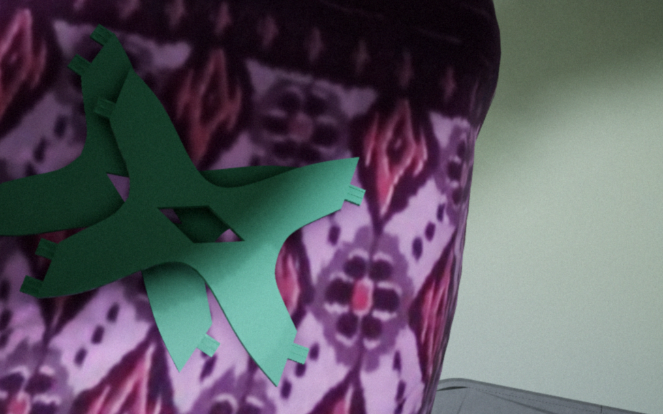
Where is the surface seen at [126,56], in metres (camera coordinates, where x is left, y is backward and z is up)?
(0.106, -0.698, 0.078)

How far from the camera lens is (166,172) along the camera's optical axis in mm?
684

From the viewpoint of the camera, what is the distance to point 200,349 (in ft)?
2.224

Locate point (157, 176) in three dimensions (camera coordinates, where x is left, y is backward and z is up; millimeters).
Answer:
(88, -683, 16)

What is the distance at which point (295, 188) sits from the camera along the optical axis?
0.695 m

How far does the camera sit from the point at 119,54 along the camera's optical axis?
698 mm

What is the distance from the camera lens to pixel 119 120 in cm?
68.5

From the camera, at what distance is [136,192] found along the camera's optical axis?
26.77 inches

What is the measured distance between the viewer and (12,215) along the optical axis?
2.208 feet

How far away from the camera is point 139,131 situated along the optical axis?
68.6cm

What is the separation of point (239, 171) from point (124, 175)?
0.059 meters

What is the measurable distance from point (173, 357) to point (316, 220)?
10.1cm

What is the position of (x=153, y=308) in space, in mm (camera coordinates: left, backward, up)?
(90, -677, -51)

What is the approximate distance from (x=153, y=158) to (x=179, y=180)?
17 mm

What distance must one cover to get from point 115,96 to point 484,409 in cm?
41.2

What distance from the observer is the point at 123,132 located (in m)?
0.684

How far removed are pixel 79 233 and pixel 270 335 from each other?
4.26 inches
